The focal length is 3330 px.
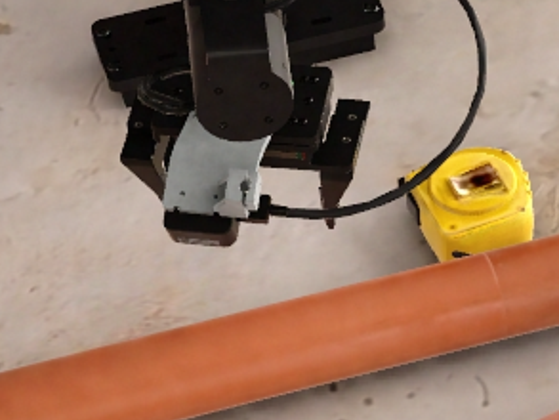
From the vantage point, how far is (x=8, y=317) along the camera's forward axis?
7.145ft

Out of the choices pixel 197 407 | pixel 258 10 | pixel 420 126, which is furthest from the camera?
pixel 420 126

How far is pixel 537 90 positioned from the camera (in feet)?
7.514

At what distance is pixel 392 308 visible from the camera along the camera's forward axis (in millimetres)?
2074

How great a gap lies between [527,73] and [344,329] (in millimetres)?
317

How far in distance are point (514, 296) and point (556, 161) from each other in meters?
0.183

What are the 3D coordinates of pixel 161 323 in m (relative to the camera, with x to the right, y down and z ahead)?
(-0.077, 0.074, 2.161)

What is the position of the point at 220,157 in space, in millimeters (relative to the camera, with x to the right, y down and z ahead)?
(-35, -31, 1974)

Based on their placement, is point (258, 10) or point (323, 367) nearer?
point (258, 10)

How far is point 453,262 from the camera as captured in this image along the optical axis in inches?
82.56

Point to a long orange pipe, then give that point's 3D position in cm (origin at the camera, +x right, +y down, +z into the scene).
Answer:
(208, 365), at (-4.4, 9.6, 205.9)

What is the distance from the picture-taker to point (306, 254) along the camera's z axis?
2195 millimetres

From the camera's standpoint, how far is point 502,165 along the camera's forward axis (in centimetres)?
218.0

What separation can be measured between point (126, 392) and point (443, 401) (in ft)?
0.658

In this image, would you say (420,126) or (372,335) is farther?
(420,126)

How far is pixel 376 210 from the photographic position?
87.36 inches

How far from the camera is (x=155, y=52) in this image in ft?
7.588
